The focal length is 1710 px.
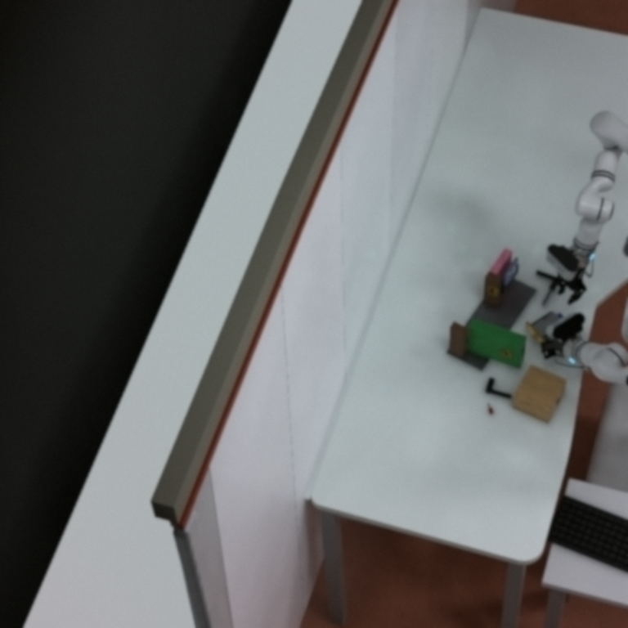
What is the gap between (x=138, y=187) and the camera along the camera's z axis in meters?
3.38

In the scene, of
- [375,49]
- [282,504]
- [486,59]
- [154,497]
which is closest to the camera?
[154,497]

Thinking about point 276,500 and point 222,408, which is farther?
point 276,500

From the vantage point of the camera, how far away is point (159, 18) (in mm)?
3274

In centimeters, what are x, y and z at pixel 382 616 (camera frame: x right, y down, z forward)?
(19.4, 85.9, 485.6)

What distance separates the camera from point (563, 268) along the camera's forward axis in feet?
13.73

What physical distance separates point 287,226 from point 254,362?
27.2 cm

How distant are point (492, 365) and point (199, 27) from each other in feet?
4.40

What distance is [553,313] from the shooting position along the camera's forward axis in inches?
174.82

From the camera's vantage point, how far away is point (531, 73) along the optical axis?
194.72 inches

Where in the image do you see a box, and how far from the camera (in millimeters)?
(535, 392), 4284 millimeters

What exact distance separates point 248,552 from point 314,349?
488mm

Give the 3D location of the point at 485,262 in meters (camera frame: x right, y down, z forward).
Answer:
(0.461, -0.137, 4.592)

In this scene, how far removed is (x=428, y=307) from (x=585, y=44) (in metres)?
1.03

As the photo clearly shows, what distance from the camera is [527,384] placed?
169.15 inches

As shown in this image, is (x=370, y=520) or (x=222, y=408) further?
(x=370, y=520)

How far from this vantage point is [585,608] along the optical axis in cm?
483.9

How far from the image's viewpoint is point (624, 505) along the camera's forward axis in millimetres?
4319
